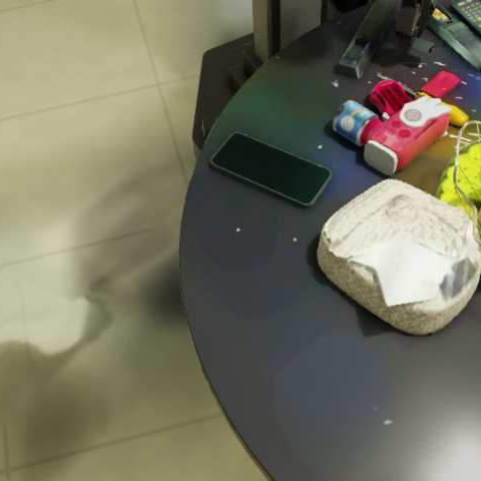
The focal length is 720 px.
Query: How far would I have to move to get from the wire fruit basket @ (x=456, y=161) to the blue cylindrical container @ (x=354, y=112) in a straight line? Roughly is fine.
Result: About 21 centimetres.
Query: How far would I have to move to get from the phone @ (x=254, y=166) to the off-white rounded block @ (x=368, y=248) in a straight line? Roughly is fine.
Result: About 25 centimetres.
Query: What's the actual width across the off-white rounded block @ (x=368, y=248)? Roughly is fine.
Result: About 20 centimetres.
